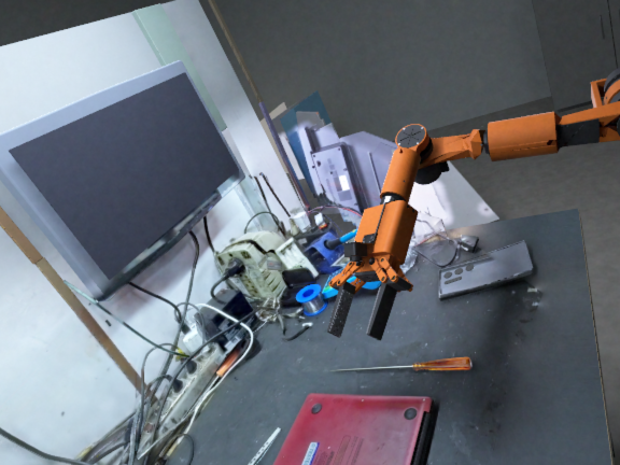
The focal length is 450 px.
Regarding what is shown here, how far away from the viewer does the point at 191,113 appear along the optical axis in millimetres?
1027

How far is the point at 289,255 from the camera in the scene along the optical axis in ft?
3.613

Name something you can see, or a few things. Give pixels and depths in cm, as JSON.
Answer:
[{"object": "phone", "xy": [483, 275], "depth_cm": 82.7}, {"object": "black cable", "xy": [180, 329], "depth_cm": 93.9}, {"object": "orange handled screwdriver", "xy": [467, 365], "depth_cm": 66.3}]

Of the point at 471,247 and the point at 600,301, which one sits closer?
the point at 471,247

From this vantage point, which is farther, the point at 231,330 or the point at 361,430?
the point at 231,330

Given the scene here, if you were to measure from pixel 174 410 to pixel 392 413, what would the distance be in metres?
0.439

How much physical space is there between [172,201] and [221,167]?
0.180m

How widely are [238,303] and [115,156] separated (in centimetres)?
39.0

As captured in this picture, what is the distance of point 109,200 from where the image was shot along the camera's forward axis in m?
0.822

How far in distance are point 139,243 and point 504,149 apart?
653mm

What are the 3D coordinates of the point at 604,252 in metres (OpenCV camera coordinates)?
(1.209, 0.082, 1.790)

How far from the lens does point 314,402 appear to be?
0.737 metres

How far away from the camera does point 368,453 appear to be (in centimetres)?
60.8

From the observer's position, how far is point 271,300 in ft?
3.640

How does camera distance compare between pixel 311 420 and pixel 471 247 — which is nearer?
pixel 311 420

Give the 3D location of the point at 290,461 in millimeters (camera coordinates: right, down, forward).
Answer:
(-28, 333, 659)

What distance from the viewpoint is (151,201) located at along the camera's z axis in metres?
0.896

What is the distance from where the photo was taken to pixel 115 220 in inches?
32.52
